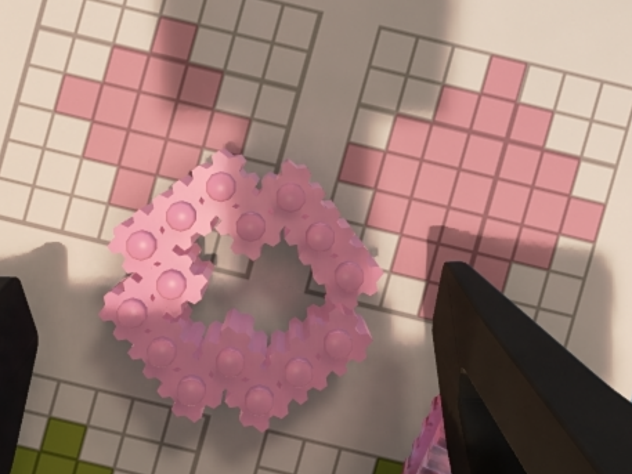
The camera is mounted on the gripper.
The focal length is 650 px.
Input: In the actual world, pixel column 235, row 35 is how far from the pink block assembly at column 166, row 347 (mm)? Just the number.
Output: 50
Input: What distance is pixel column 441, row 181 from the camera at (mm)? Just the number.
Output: 107
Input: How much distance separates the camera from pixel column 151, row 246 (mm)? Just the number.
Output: 95
